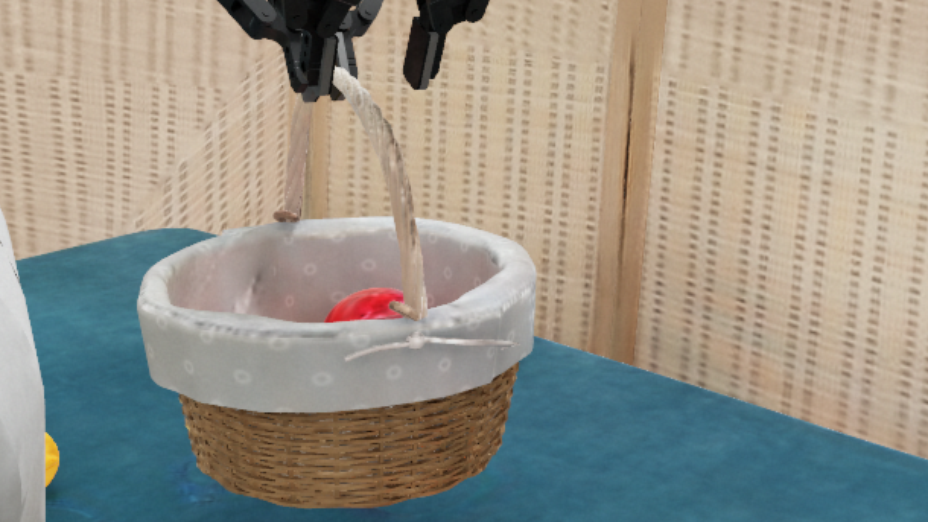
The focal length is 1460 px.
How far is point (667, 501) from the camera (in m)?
1.07
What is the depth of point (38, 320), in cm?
137.4
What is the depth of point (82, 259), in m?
1.56
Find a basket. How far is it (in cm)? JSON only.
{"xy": [382, 440], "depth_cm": 79.4}
